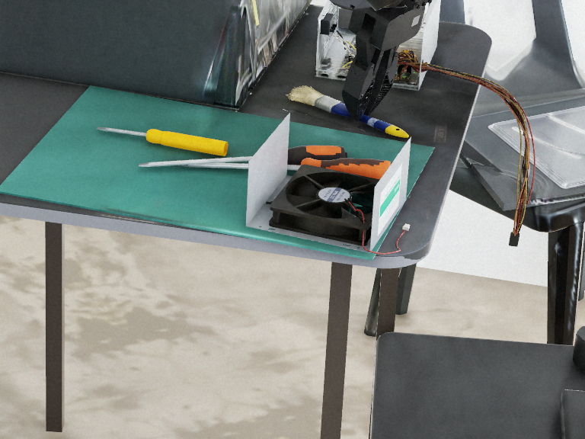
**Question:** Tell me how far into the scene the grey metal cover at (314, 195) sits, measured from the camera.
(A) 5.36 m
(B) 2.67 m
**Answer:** B

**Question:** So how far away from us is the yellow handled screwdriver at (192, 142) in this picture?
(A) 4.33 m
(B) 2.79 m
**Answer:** B

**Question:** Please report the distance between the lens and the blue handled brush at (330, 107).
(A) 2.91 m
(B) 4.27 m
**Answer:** A

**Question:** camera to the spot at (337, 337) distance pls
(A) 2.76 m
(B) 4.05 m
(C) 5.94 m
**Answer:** A

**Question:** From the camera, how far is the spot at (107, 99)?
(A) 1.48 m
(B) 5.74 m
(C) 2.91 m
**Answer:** C

